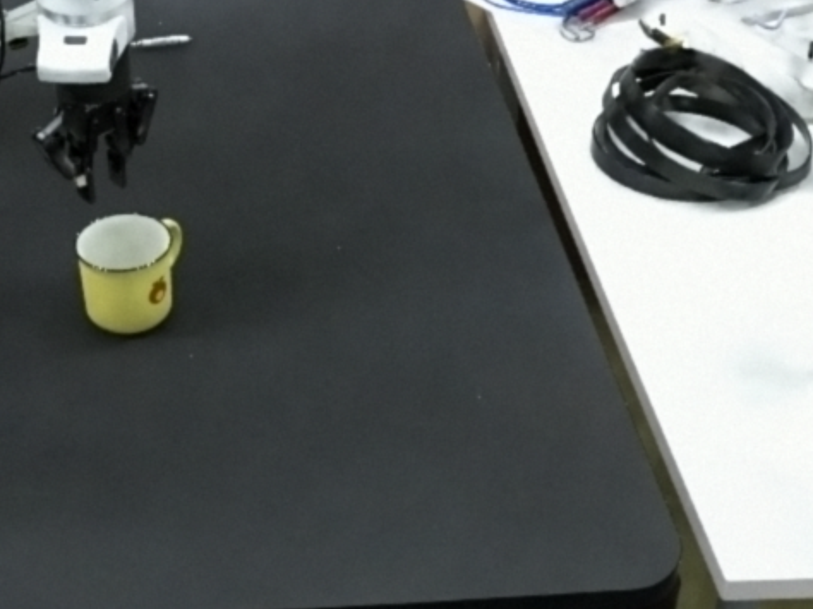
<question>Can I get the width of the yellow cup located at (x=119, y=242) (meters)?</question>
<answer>It's about 0.09 meters across.</answer>
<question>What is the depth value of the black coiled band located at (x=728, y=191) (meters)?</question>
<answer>Looks like 1.61 meters.</answer>
